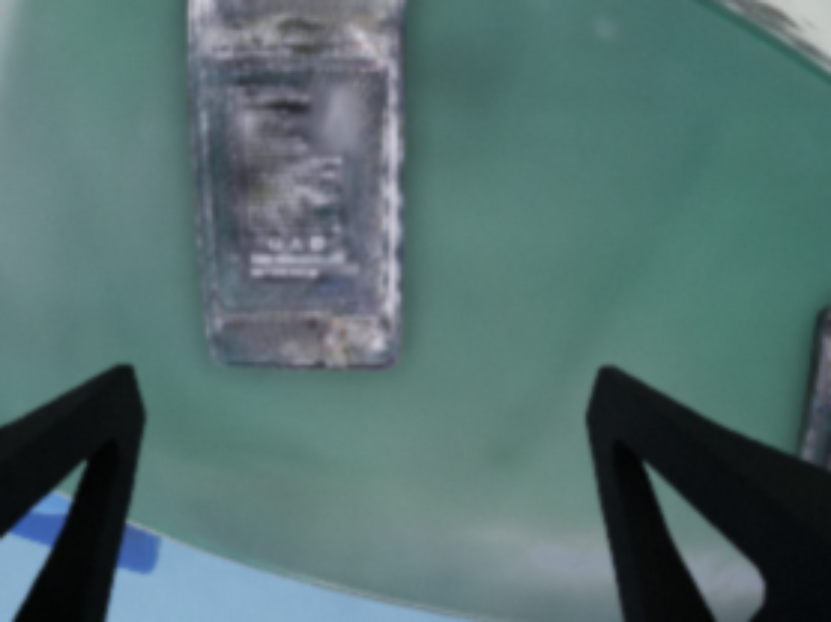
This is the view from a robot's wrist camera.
how much to move the arm left or right and up or down so it lines up with the spot at pixel x=273, y=43
Report lengths in cm.
3.2 cm left, 4.4 cm up

Is the phone at pixel x=294, y=300 less than 8 cm away from the gripper tips or not?
no

what is distance of the spot at pixel x=273, y=43 to the camera
Report lengths in cm.
about 20.4 cm

